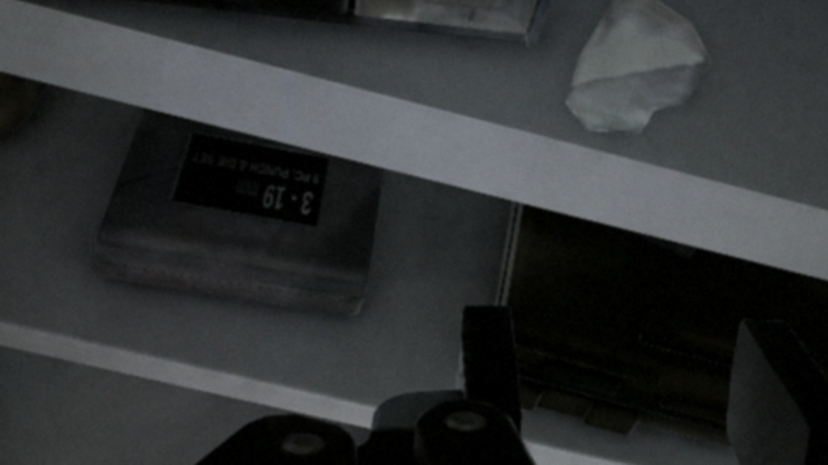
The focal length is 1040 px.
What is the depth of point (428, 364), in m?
0.607
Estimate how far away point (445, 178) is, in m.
0.407
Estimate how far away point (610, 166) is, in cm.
39.1
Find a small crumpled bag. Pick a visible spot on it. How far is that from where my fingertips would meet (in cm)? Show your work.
Where the fingertips would meet: pixel (619, 366), depth ≈ 17.0 cm
Small crumpled bag: pixel (649, 58), depth ≈ 42.2 cm
Forward = object depth - fingertip depth = 42.2 - 17.0 = 25.2 cm
Right of the fingertips ≈ 4.2 cm
Down from the fingertips ≈ -9.3 cm
Total distance = √(forward² + right² + down²) = √(25.2² + 4.2² + (-9.3)²) = 27.2 cm
